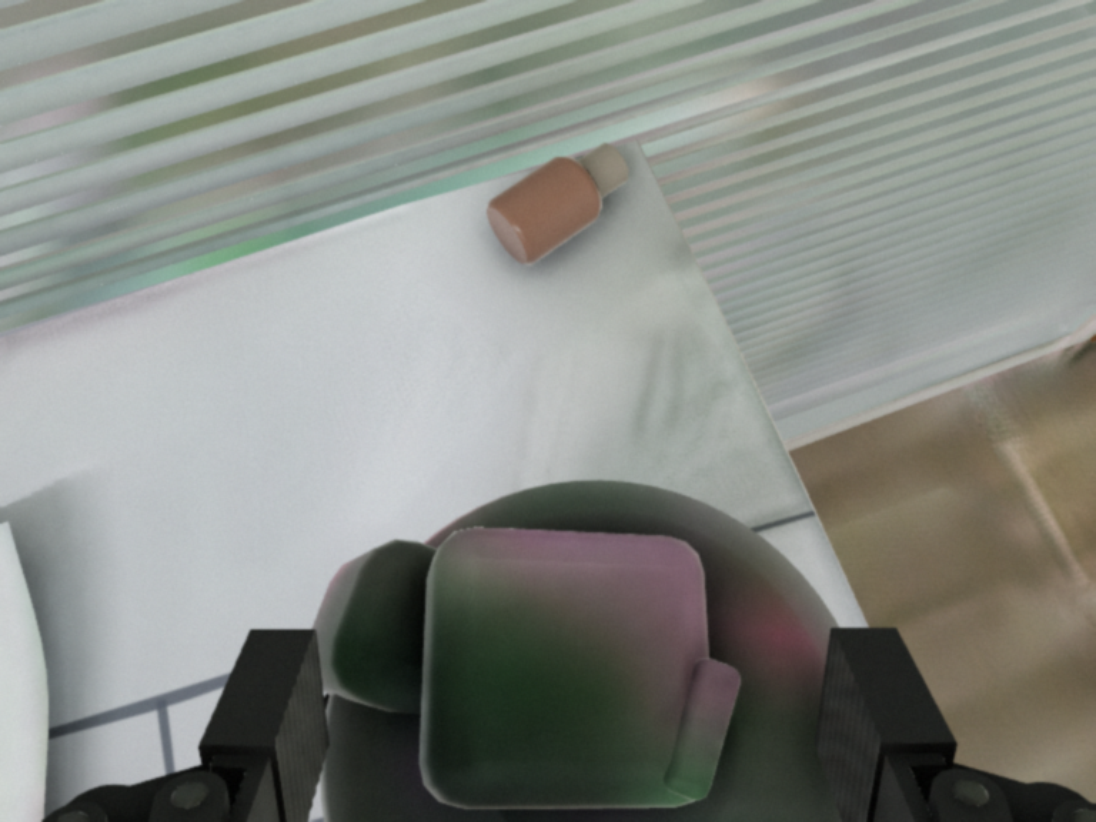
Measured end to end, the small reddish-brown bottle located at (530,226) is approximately 4.4 centimetres.
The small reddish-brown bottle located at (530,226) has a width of 2.9 centimetres.
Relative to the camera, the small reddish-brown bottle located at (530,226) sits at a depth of 36.8 centimetres.
